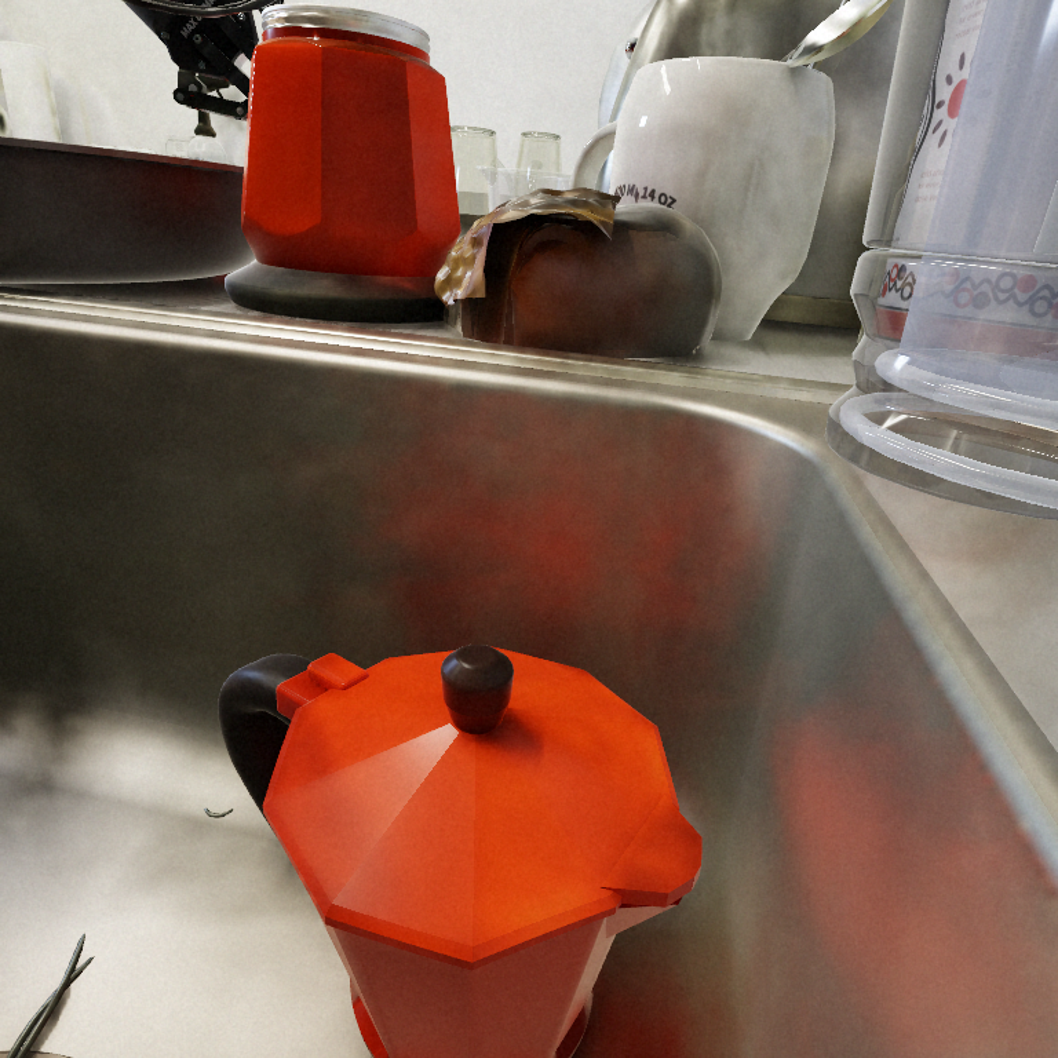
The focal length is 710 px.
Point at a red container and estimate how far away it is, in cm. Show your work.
Position in the image: (371, 126)
Edges: (335, 320), (371, 18)
Apparent span = sqrt((371 - 335)^2 + (320 - 18)^2) = 304 px
Physical span ≈ 11.7 cm
Depth = focal length * physical span / apparent span = 710 * 11.7 / 304 = 27.3 cm
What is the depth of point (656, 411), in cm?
22.1
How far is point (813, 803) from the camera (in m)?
0.14
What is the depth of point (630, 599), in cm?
24.9
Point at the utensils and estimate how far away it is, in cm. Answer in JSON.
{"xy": [858, 11], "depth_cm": 27.5}
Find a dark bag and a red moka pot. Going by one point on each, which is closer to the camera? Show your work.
Dark bag: pixel (599, 250), depth ≈ 26.1 cm
Red moka pot: pixel (484, 879), depth ≈ 15.3 cm
Compare the depths: 15.3 < 26.1
Closer: red moka pot
